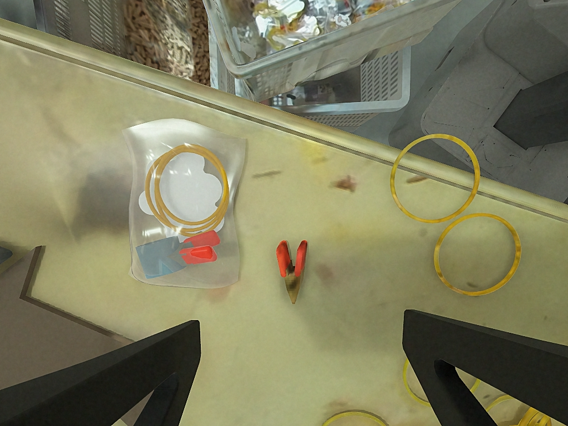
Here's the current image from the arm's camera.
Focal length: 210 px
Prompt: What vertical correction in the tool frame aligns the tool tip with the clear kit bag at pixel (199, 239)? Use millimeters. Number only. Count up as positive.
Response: +25

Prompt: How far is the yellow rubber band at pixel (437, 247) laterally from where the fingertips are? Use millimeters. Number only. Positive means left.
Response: -79

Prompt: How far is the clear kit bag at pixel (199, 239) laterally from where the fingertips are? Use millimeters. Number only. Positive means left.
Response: +47

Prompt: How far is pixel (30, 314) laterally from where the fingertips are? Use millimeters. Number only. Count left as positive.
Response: +152

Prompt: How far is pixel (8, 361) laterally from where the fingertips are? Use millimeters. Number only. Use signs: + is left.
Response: +169

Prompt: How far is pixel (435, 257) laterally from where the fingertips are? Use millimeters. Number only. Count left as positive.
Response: -78

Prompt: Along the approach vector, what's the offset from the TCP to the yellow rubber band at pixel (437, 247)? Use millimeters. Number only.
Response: 45

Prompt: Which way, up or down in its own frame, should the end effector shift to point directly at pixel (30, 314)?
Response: down

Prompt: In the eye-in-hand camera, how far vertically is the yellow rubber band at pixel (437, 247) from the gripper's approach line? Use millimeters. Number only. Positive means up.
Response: +18

